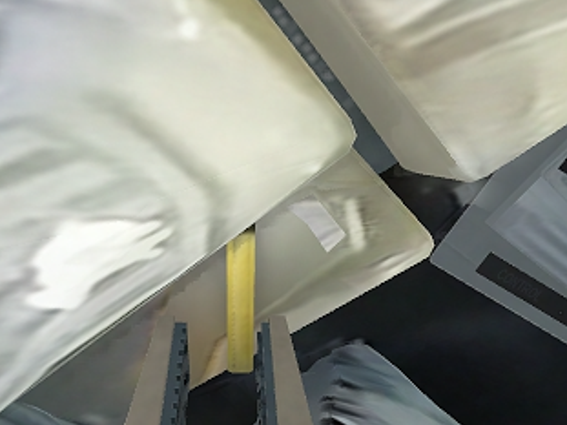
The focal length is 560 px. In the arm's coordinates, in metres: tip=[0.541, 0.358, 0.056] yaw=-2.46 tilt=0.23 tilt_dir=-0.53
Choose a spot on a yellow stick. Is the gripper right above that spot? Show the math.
Yellow stick: at (241, 294)
Going straight down, the gripper lands at: (239, 274)
Offset right in the picture: about 0.001 m
Offset up in the picture: about -0.008 m
Picture right, in the arm's axes = (cos(yaw), sin(yaw)) = (cos(-2.46), sin(-2.46)) = (-0.777, -0.630)
Picture up, in the arm's axes = (-sin(yaw), cos(yaw)) = (0.630, -0.777)
Move = offset right * picture right + offset up * picture up = 0.001 * (-0.777, -0.630) + (-0.008) * (0.630, -0.777) = (-0.006, 0.006) m
Goal = tip + move = (0.541, 0.358) + (-0.006, 0.006) = (0.535, 0.364) m
Distance to move = sqrt((-0.006)^2 + 0.006^2) = 0.008 m
Lined up (within 0.02 m)? 0.008 < 0.02, so yes
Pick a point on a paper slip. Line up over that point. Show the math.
Paper slip: at (312, 208)
Going straight down, the gripper lands at: (239, 274)
Offset right in the picture: about 0.026 m
Offset up in the picture: about 0.023 m
Picture right, in the arm's axes = (cos(yaw), sin(yaw)) = (cos(-2.46), sin(-2.46)) = (-0.777, -0.630)
Picture up, in the arm's axes = (-sin(yaw), cos(yaw)) = (0.630, -0.777)
Move = offset right * picture right + offset up * picture up = 0.026 * (-0.777, -0.630) + 0.023 * (0.630, -0.777) = (-0.006, -0.034) m
Goal = tip + move = (0.541, 0.358) + (-0.006, -0.034) = (0.535, 0.324) m
Distance to move = sqrt((-0.006)^2 + (-0.034)^2) = 0.035 m
Lined up already (within 0.02 m)? 0.035 >= 0.02, so no
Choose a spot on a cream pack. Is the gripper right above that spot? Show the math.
Cream pack: at (61, 55)
Going straight down, the gripper lands at: (239, 274)
Offset right in the picture: about -0.036 m
Offset up in the picture: about 0.073 m
Picture right, in the arm's axes = (cos(yaw), sin(yaw)) = (cos(-2.46), sin(-2.46)) = (-0.777, -0.630)
Picture up, in the arm's axes = (-sin(yaw), cos(yaw)) = (0.630, -0.777)
Move = offset right * picture right + offset up * picture up = -0.036 * (-0.777, -0.630) + 0.073 * (0.630, -0.777) = (0.074, -0.034) m
Goal = tip + move = (0.541, 0.358) + (0.074, -0.034) = (0.615, 0.324) m
Distance to move = sqrt(0.074^2 + (-0.034)^2) = 0.081 m
Lined up (within 0.02 m)? 0.081 >= 0.02, so no
